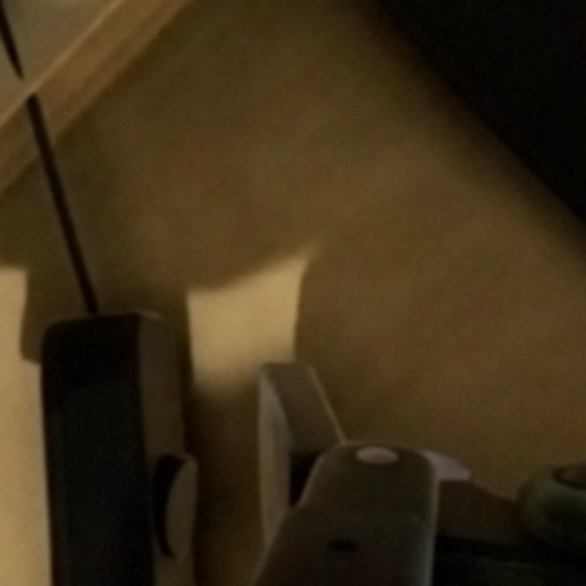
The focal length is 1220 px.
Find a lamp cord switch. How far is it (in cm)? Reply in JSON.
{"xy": [113, 532], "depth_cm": 16.8}
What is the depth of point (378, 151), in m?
0.183
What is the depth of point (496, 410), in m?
0.172
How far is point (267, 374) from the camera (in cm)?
15.5
